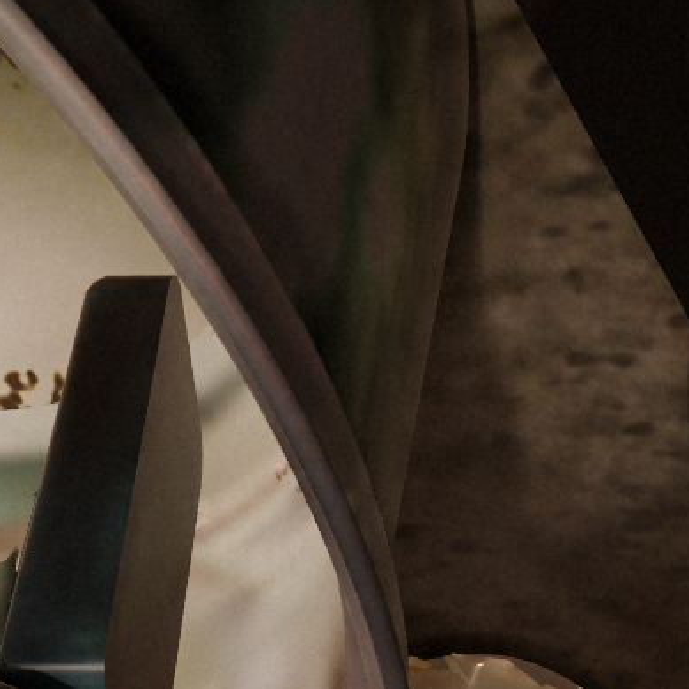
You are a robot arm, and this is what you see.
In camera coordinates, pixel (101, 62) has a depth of 7.0 centimeters.
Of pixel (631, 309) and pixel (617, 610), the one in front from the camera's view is pixel (631, 309).
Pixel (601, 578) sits 21.3 centimeters from the camera.
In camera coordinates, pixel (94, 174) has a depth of 17.9 centimeters.
